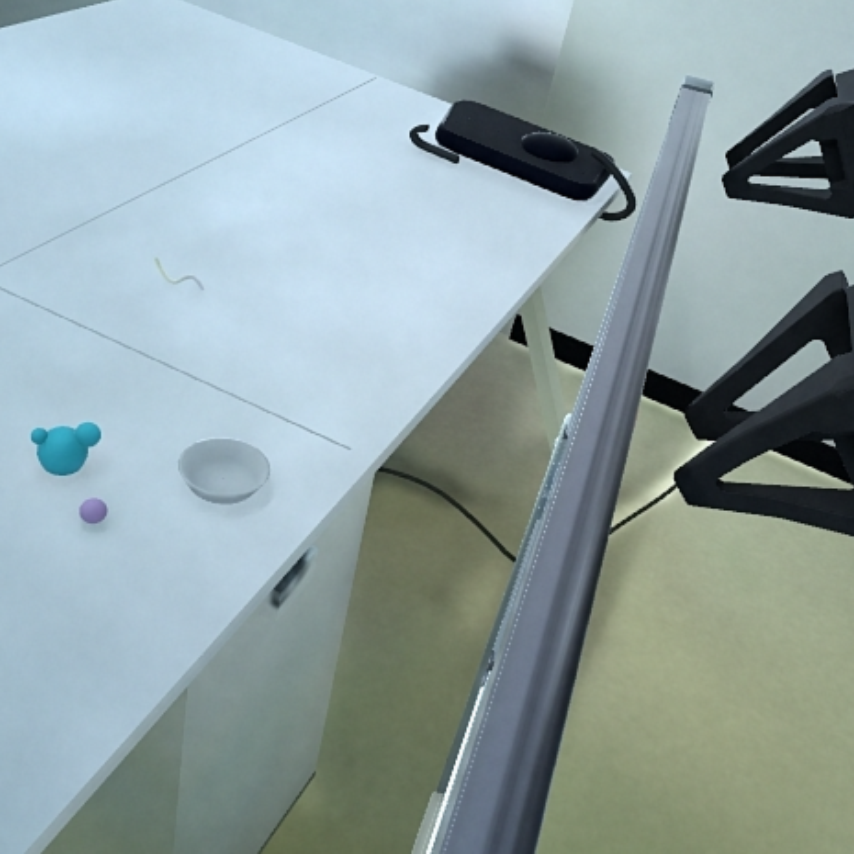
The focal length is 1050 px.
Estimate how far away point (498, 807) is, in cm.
22.3
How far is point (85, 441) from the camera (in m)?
1.110
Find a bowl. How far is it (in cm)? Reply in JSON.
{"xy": [210, 478], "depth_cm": 116.5}
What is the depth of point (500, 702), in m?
0.245
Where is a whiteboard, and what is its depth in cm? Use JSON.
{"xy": [539, 629], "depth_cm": 26.6}
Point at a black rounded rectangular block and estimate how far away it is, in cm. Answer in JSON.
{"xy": [507, 153], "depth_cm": 202.2}
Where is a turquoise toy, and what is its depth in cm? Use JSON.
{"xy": [52, 454], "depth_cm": 110.0}
